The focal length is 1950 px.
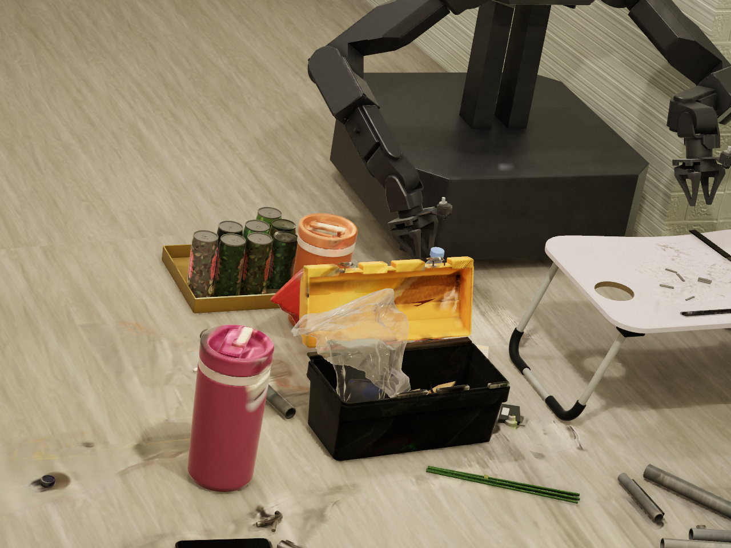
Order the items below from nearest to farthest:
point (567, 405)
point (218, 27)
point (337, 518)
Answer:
point (337, 518) → point (567, 405) → point (218, 27)

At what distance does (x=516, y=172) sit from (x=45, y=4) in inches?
72.37

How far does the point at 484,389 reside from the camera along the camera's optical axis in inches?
148.11

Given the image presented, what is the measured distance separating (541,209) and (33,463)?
1.442 m

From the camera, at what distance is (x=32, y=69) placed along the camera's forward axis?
5189 mm

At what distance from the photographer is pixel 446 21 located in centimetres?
561.1

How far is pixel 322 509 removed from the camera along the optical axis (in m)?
3.566

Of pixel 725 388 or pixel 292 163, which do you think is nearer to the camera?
pixel 725 388

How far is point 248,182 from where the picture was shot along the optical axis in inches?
187.46

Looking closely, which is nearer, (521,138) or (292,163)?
(521,138)

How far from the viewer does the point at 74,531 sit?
11.140 feet

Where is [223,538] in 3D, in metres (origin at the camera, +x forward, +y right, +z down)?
(3.440, -0.252, 0.468)

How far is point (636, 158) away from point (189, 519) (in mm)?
1634

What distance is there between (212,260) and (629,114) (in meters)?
1.244

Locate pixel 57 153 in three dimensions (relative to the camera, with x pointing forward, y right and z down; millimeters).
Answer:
(4749, -752, -293)

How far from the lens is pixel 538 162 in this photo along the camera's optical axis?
14.727 feet

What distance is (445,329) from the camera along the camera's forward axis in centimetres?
393.4
